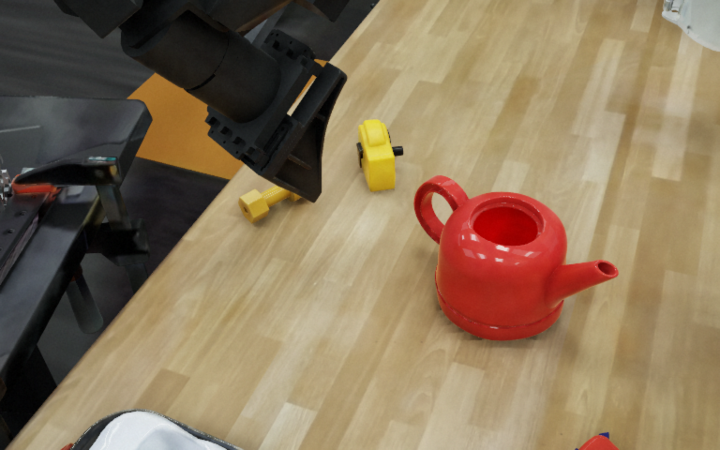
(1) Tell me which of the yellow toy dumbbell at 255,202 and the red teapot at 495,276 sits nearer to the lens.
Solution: red teapot
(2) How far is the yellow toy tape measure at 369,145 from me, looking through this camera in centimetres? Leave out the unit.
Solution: 76.9
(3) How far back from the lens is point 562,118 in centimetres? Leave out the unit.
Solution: 86.4
